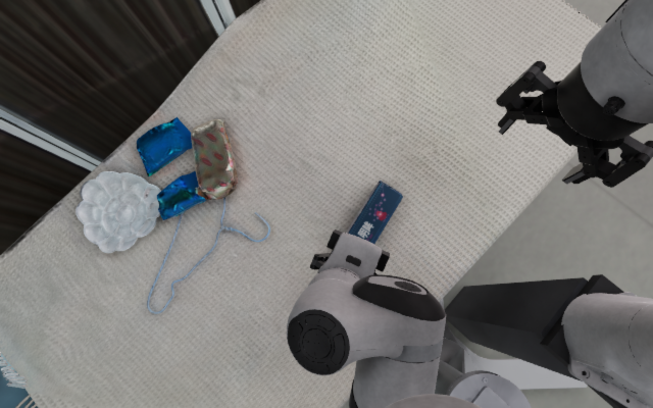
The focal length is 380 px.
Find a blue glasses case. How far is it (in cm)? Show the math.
Location: (378, 206)
Edges: (362, 206), (387, 221)
Size in pixels = sqrt((387 - 362)**2 + (221 - 206)**2) = 29 px
True size ~ 5.6 cm
Depth = focal length * true size / size in pixels = 380 * 5.6 / 29 = 73.4 cm
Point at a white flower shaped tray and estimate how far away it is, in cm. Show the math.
Location: (117, 211)
Edges: (75, 210), (160, 214)
Size in pixels = sqrt((160 - 75)**2 + (214 - 210)**2) = 85 px
True size ~ 17.5 cm
Depth = focal length * true size / size in pixels = 380 * 17.5 / 85 = 78.2 cm
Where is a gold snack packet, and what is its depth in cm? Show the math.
Location: (219, 184)
Edges: (211, 120), (217, 199)
Size in pixels = sqrt((217 - 211)**2 + (199 - 120)**2) = 79 px
True size ~ 16.9 cm
Depth = focal length * true size / size in pixels = 380 * 16.9 / 79 = 81.3 cm
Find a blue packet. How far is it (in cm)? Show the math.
Location: (165, 149)
Edges: (141, 159), (186, 128)
Size in pixels = sqrt((186 - 141)**2 + (159 - 128)**2) = 55 px
True size ~ 11.5 cm
Depth = focal length * true size / size in pixels = 380 * 11.5 / 55 = 79.5 cm
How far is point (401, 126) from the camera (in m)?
0.806
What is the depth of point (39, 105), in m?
0.966
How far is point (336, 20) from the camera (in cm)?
87.5
